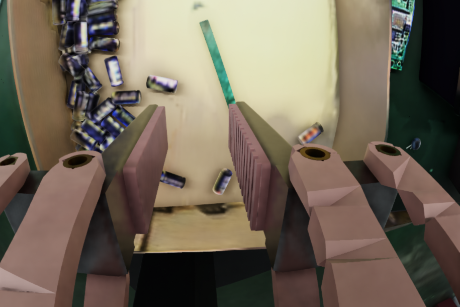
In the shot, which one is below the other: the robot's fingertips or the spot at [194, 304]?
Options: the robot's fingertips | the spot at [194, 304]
the spot at [194, 304]
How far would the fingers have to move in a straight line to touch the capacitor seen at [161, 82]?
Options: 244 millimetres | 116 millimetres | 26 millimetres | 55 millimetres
55 millimetres
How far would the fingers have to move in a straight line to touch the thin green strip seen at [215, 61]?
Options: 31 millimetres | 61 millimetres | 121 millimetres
61 millimetres
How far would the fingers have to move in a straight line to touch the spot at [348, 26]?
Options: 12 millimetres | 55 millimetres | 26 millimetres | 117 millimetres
117 millimetres
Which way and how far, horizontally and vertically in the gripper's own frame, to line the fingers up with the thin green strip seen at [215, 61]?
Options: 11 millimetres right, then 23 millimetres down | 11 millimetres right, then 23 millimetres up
11 millimetres right, then 23 millimetres up
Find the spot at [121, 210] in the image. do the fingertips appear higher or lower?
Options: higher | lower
higher
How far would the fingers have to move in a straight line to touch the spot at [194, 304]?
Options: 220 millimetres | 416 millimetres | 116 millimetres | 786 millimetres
416 millimetres
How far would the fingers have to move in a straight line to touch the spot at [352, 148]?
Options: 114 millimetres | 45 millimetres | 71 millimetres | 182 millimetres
114 millimetres
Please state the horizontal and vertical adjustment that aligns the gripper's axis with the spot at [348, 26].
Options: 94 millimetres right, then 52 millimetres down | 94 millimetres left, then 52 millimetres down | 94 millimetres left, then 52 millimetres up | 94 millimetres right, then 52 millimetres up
94 millimetres right, then 52 millimetres up
